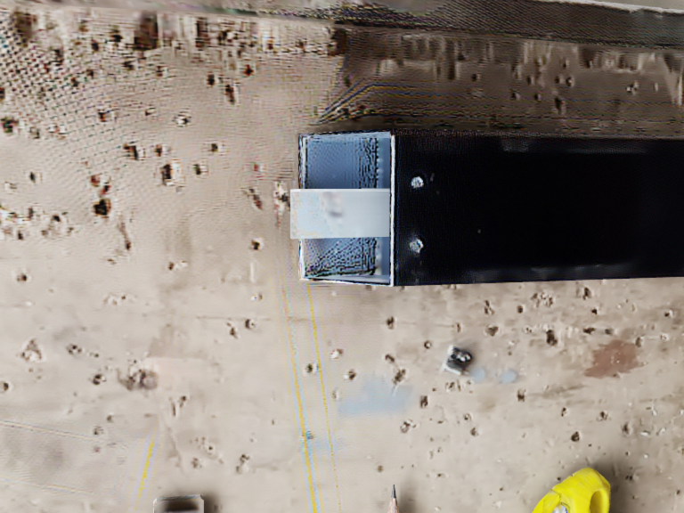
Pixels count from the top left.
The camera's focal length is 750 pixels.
From this vantage point, how far off is the small silver metal bracket at (x=366, y=204) in inches? Just the number.
10.5

Distance of the spot at pixel (x=618, y=188) from the lens in inches? Just the number.
10.4

Could you work out the distance between the small silver metal bracket at (x=366, y=204) and the spot at pixel (x=664, y=196) in inches? Just the number.
4.2

Give me the range from the camera to the spot at pixel (x=651, y=267). Report lengths in inches. Just the number.
10.6

